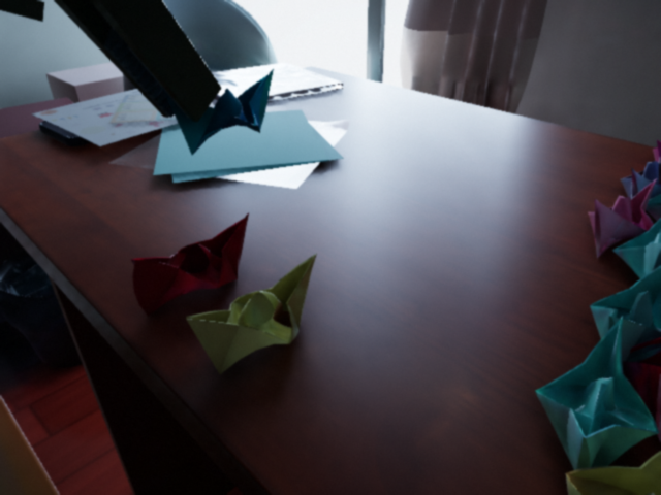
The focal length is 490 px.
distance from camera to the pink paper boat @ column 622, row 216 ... 0.330 m
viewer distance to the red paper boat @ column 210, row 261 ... 0.287 m
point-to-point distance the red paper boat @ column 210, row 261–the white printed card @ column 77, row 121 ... 0.326 m
